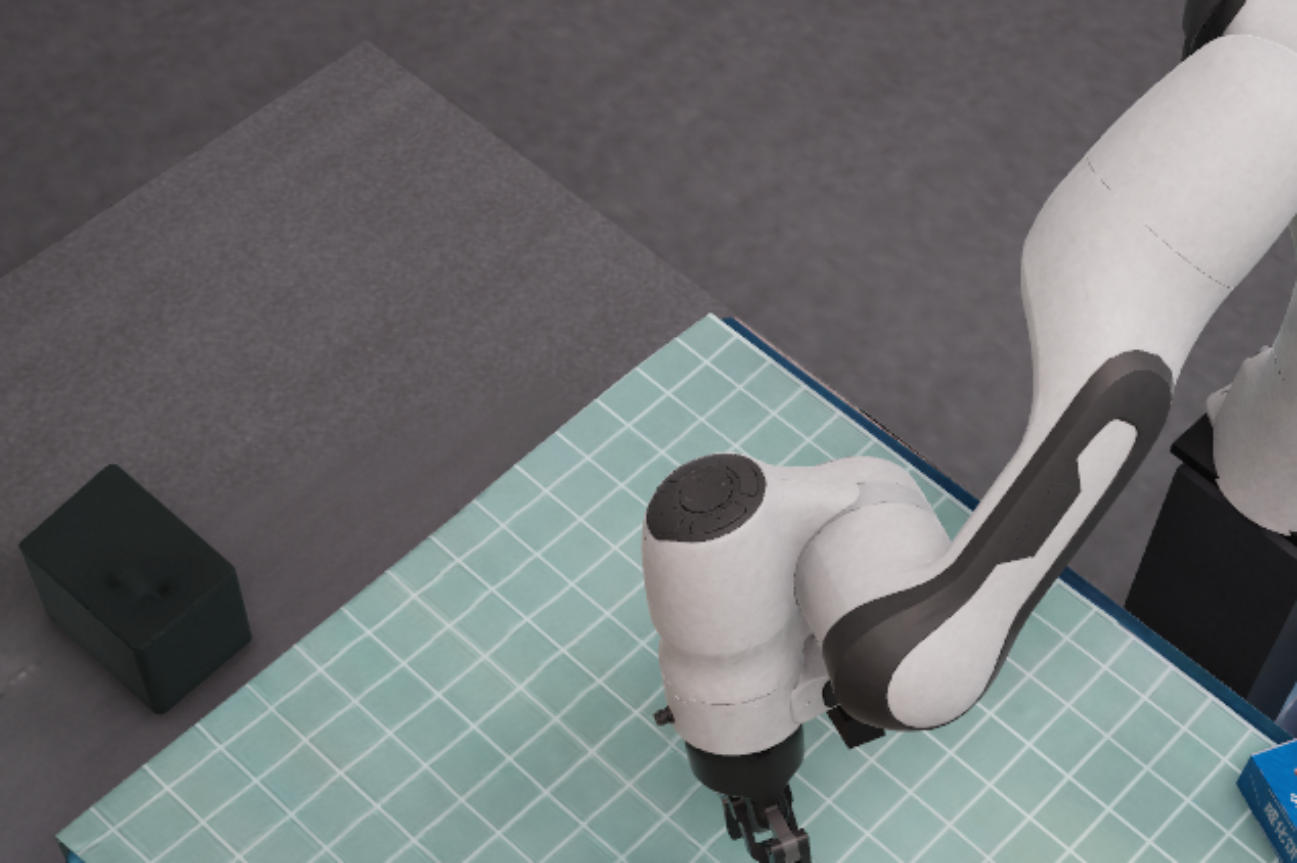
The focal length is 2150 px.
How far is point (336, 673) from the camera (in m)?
1.62
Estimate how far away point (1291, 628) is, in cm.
186.2
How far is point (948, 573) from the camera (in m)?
1.17
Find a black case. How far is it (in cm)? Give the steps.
Position in the image: (119, 538)
Opposite edges: (53, 513), (222, 665)
Apparent size = √((222 - 53)² + (665 - 513)²) = 227 px
Physical size ≈ 25.2 cm
Depth = focal length · physical size / apparent size = 2150 · 25.2 / 227 = 238.7 cm
